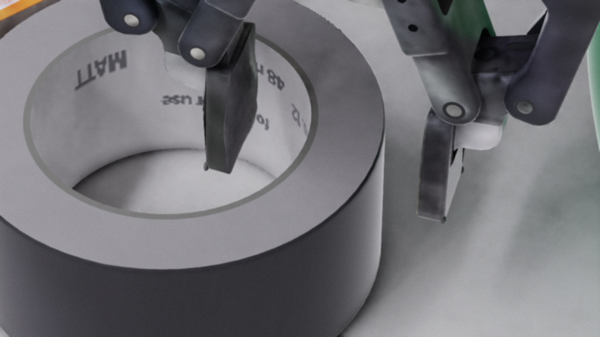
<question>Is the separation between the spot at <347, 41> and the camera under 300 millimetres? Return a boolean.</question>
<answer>False</answer>
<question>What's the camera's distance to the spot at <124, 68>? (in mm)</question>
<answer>Around 683 millimetres</answer>
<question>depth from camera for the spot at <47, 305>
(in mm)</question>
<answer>Around 629 millimetres</answer>
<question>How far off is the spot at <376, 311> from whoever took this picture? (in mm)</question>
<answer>Around 664 millimetres</answer>
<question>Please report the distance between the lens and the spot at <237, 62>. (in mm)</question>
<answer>Around 619 millimetres</answer>
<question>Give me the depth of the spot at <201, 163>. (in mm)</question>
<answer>Around 706 millimetres</answer>
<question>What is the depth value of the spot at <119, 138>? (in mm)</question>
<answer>Around 701 millimetres</answer>
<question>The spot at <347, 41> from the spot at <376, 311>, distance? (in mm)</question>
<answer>Around 76 millimetres</answer>
